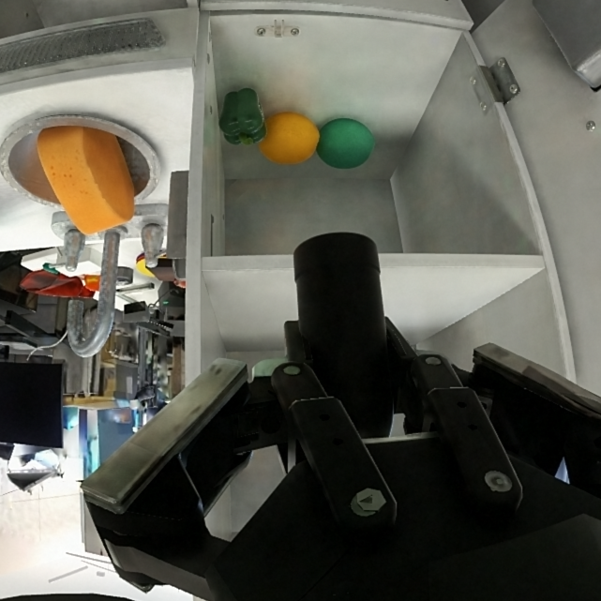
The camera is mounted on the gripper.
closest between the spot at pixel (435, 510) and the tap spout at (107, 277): spot at pixel (435, 510)
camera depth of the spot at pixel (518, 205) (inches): 12.4
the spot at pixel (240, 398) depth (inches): 4.4
